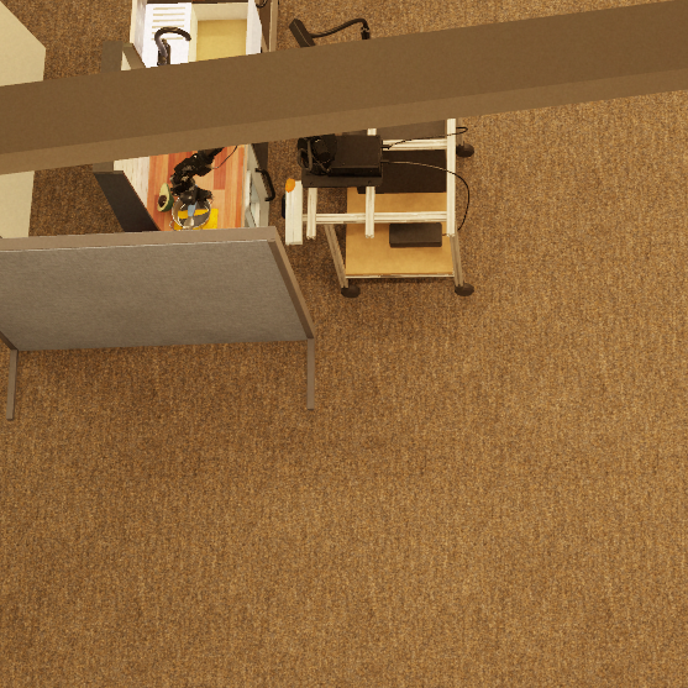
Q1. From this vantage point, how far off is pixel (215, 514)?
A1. 477 cm

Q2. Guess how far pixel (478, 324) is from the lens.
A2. 489 cm

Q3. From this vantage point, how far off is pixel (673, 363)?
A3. 479 cm

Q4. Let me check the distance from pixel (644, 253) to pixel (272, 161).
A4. 107 cm

